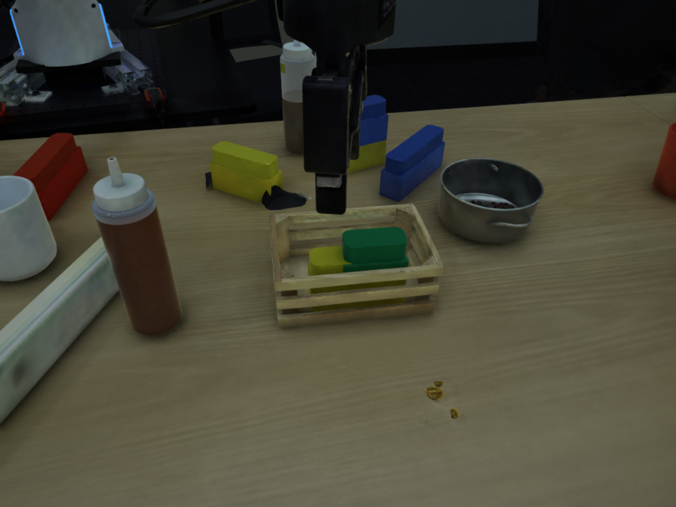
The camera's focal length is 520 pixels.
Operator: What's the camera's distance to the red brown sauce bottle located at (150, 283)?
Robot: 17.8in
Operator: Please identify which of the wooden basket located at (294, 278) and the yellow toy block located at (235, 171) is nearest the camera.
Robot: the wooden basket
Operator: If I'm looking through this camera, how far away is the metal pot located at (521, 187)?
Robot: 25.9in
